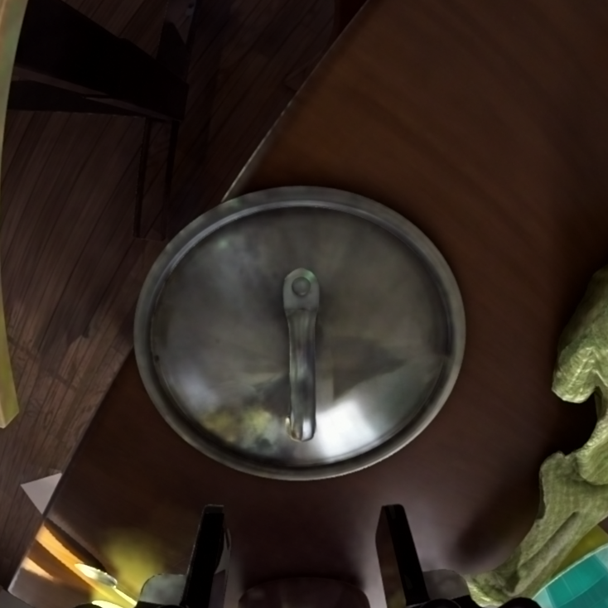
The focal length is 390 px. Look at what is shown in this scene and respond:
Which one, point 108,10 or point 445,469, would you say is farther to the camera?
point 108,10

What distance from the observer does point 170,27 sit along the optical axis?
0.663 m

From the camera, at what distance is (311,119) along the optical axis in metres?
0.176

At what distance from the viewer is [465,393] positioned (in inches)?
9.42

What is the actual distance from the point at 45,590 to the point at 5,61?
2.063ft

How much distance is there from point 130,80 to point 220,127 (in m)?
0.439

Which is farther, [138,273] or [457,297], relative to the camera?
[138,273]

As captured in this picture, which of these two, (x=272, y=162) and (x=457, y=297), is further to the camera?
(x=457, y=297)

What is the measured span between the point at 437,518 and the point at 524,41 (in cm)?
35.0

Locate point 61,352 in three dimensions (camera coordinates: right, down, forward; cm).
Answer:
(-74.9, 17.7, 106.7)

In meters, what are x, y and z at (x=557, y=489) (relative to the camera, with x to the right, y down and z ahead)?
(0.211, 0.166, 0.263)

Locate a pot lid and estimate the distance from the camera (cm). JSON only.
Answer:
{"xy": [349, 330], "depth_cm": 20.9}

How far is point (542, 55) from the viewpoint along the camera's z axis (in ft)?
0.531

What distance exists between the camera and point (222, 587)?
9.5cm

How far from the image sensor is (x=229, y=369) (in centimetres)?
21.7

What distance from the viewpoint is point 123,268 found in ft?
3.192

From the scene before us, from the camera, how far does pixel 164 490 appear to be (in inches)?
10.53

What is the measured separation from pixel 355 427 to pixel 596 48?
0.284 meters
